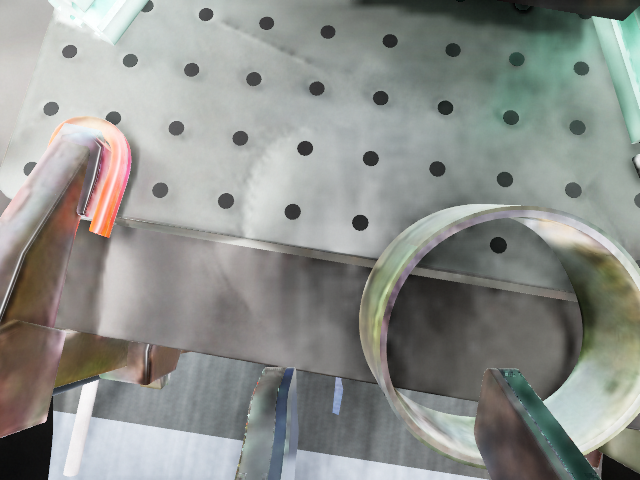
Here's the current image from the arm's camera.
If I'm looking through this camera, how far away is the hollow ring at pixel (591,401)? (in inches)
4.6 in

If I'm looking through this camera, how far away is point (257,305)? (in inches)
5.6 in

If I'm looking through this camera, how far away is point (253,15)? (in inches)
5.8 in

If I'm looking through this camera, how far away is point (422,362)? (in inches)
5.4 in

